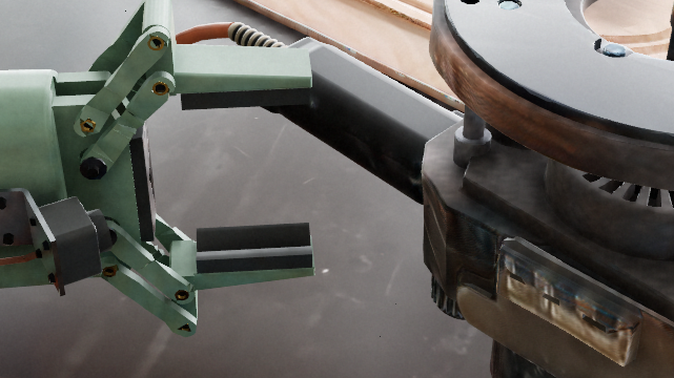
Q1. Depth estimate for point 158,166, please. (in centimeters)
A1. approx. 71.2 cm

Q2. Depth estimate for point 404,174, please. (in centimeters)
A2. approx. 47.3 cm

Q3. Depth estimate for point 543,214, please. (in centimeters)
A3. approx. 41.8 cm

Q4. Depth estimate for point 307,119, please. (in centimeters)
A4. approx. 50.8 cm

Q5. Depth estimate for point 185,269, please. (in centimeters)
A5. approx. 50.7 cm

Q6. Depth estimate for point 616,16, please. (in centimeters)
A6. approx. 81.3 cm

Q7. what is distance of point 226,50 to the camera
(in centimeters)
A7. approx. 45.9 cm

